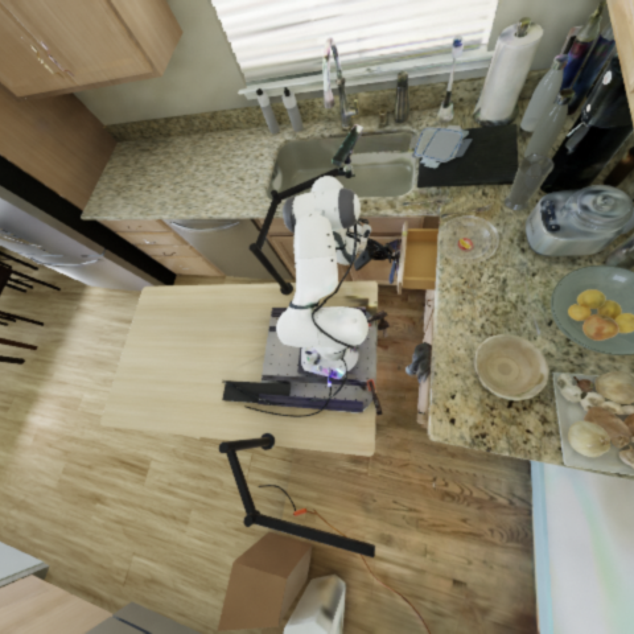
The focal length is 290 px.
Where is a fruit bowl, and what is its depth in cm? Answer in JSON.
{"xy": [606, 281], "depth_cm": 94.6}
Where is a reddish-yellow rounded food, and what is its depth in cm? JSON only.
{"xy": [602, 329], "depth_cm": 87.7}
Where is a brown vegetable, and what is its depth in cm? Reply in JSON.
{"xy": [617, 428], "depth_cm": 80.9}
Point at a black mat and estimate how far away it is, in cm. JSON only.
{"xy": [493, 156], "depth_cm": 123.8}
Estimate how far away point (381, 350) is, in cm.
200.2
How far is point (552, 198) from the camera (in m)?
1.001
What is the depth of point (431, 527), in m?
1.608
